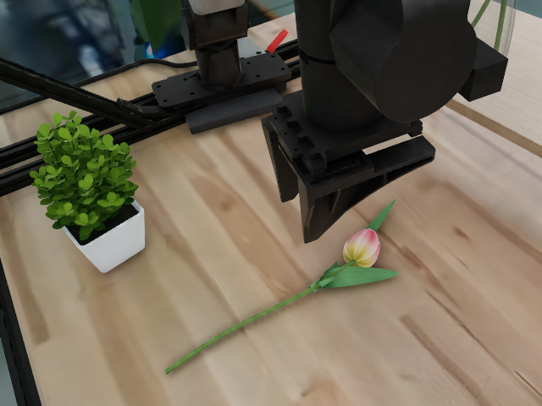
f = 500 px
Relative to the camera, pixel (375, 101) sits at a depth of 244 millimetres.
Taking depth into account, pixel (285, 197) and pixel (384, 401) are 196 millimetres apart.
Seen from the camera, the pink tulip flower at (368, 244) lies at a depth of 508 millimetres.
Comparing pixel (384, 401) and pixel (269, 235), the more distant object is pixel (269, 235).
The 3D distance between pixel (225, 334) and the pink tulip flower at (368, 244) comes to 168 millimetres.
The camera sees pixel (285, 197) at a depth of 442 millimetres.
